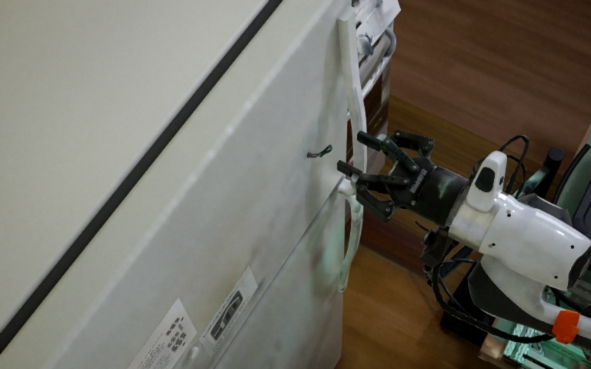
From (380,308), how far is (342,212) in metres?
1.04

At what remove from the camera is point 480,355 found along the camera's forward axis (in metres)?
1.81

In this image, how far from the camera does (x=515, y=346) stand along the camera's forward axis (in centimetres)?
178.4

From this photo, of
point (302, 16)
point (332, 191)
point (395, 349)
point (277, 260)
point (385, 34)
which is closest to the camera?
point (302, 16)

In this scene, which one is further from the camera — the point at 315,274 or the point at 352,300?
the point at 352,300

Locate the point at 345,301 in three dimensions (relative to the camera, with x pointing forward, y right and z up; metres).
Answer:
(2.659, 0.159, -0.371)

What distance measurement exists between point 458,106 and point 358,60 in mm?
999

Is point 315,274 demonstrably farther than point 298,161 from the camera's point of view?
Yes

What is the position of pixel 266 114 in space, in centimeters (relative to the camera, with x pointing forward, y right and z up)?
(104.8, -3.6, 8.8)

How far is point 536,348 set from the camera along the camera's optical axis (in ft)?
5.86

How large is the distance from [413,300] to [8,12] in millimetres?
1841

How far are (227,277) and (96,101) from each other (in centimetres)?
34.5

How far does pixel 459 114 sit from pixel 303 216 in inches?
66.55

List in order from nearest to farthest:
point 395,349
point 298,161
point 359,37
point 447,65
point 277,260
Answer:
point 298,161, point 277,260, point 359,37, point 395,349, point 447,65

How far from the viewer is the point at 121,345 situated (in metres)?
0.98

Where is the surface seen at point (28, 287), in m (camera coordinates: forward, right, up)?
(0.885, -0.282, -0.108)

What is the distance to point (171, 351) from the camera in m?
1.14

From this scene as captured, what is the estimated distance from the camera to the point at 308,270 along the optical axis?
1636mm

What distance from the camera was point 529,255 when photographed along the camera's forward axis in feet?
3.54

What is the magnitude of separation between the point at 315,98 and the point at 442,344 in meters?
1.58

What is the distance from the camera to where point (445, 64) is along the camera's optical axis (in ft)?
10.15

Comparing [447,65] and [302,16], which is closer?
[302,16]

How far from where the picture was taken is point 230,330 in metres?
1.35
